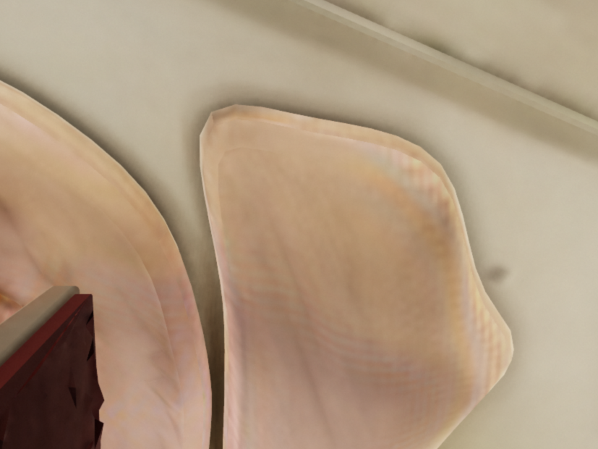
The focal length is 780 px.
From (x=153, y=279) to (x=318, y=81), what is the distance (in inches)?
1.73

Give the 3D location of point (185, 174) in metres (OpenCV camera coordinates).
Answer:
(-0.020, -0.009, 0.141)

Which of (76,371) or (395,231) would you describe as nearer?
(76,371)

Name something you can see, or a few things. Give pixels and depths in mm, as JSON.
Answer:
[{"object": "raw chicken", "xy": [330, 322], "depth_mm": 130}]

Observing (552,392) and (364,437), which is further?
(552,392)

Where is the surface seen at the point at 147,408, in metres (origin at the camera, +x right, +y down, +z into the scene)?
(-0.031, 0.037, 0.159)

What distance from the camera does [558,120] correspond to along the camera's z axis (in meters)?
0.135

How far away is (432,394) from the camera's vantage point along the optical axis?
14.0 centimetres

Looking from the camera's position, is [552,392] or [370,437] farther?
[552,392]

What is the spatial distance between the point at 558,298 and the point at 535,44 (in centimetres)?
5.0

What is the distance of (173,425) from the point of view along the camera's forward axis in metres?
0.160

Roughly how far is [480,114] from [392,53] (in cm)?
1.9

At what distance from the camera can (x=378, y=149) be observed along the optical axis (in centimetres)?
12.6

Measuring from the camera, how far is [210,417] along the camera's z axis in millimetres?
162

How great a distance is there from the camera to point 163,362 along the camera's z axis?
0.480 feet

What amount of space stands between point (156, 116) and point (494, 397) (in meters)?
0.093

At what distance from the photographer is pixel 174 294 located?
0.140 metres

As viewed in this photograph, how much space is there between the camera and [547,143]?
0.138 meters
